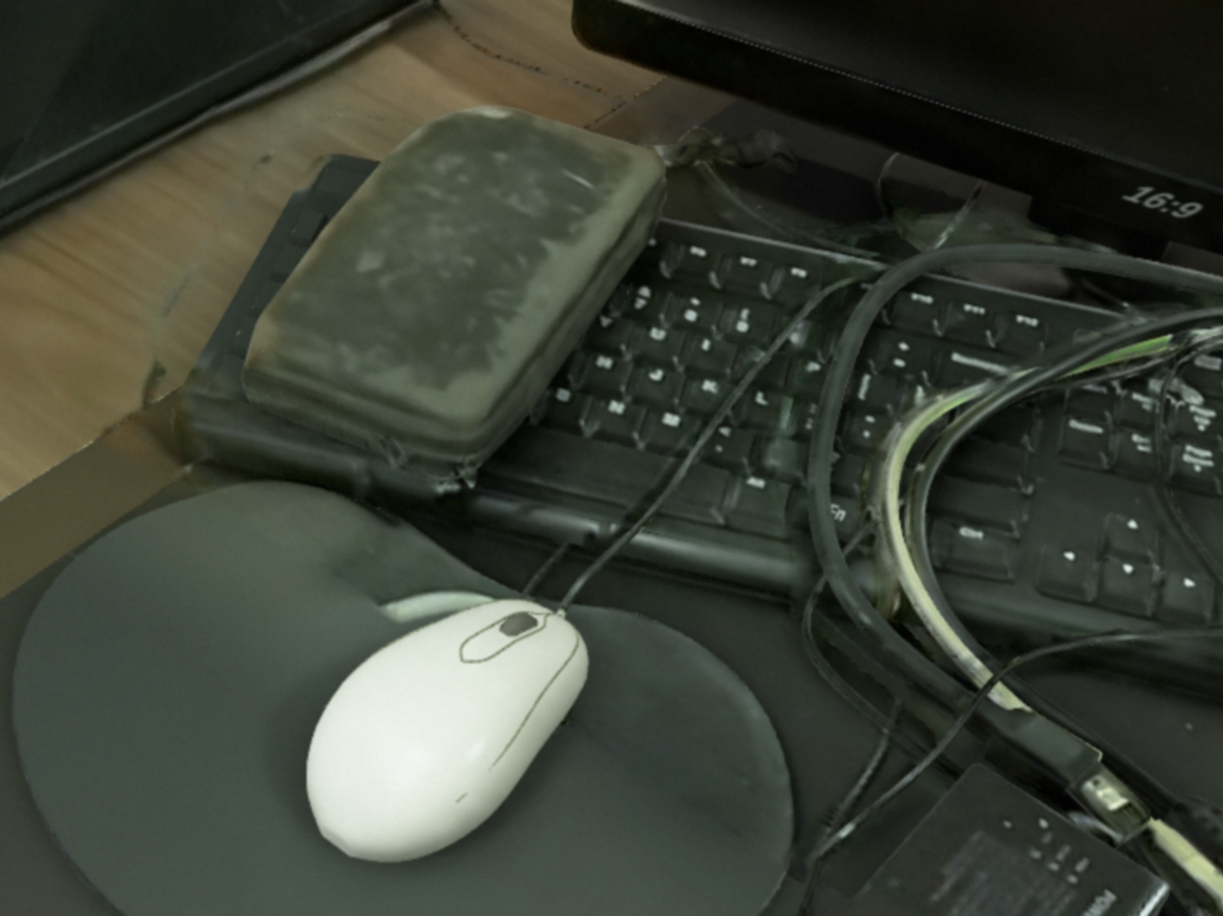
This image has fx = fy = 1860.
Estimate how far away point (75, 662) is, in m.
0.56
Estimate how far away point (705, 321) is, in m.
0.66
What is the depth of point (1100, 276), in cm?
71.5
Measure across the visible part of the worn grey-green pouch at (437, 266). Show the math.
Real size: about 9.7 cm
Edge pixels: (346, 202), (568, 358)
Size in the image = sqrt((568 - 346)^2 + (358 - 202)^2) = 271 px
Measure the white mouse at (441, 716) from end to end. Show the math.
Real size: about 9.4 cm
Edge pixels: (342, 849), (528, 601)
Size in the image = sqrt((528 - 342)^2 + (849 - 601)^2) = 310 px
